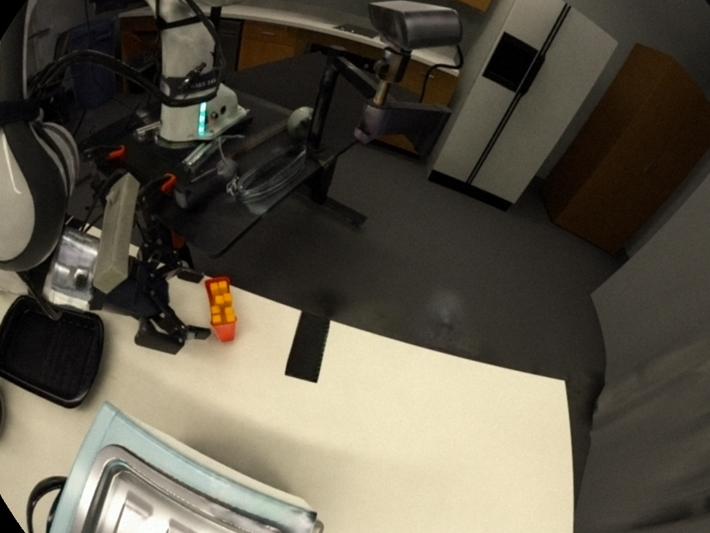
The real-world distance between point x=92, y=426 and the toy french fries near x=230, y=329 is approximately 252 millimeters.
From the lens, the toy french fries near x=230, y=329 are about 403 millimeters away.
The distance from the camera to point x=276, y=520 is 157 millimeters.
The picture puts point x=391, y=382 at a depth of 457 millimeters.
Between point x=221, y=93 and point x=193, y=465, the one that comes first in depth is point x=193, y=465.
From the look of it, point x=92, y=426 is 154 millimeters from the camera.
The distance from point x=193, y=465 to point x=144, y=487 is 48 millimeters.
